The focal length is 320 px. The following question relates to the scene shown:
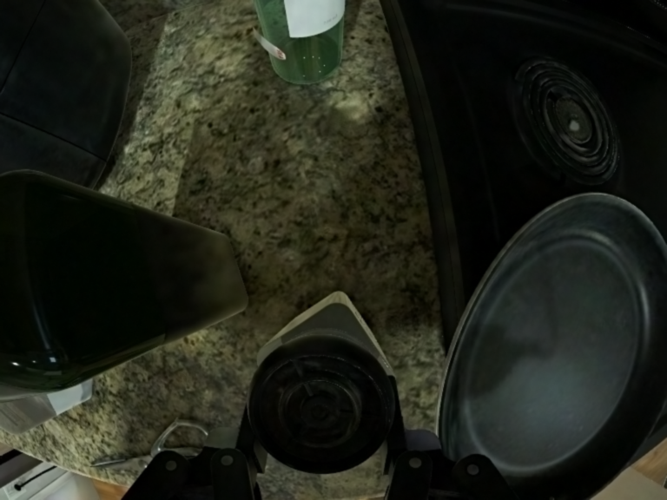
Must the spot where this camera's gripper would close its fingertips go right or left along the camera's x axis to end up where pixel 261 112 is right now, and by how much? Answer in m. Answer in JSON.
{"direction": "left", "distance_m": 0.066}

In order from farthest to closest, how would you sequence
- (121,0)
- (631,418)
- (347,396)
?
(121,0)
(631,418)
(347,396)

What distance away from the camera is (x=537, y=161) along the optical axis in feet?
0.780

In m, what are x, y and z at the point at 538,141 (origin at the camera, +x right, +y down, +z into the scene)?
(0.175, -0.093, 0.221)

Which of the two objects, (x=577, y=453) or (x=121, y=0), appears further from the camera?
(x=121, y=0)

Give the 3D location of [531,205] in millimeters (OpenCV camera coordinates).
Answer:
(167, -38, 231)

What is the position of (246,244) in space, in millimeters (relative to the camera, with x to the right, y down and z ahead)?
(-78, -5, 277)

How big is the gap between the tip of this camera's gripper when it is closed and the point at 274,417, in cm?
3.3

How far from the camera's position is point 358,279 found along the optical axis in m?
0.275

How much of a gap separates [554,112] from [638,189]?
148mm

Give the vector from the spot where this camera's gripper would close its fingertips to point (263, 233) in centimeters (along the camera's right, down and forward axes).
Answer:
(-5.8, -7.5, 14.8)

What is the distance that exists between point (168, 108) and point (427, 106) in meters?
0.263

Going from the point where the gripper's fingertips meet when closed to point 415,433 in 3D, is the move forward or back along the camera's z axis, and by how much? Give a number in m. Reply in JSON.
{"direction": "back", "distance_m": 0.032}

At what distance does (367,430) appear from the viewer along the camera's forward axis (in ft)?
0.326

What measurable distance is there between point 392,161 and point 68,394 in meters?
0.402

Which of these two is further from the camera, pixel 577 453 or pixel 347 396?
pixel 577 453

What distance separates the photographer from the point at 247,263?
0.904 ft

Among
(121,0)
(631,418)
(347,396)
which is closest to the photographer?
(347,396)

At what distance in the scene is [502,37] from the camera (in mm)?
244

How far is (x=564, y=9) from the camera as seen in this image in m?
0.239

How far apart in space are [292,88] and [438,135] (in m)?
0.152

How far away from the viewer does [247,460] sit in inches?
3.44

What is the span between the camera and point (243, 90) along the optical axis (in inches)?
11.29

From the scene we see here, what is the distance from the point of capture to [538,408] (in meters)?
0.202

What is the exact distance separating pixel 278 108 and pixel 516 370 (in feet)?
1.021

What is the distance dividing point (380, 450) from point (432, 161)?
0.225 m
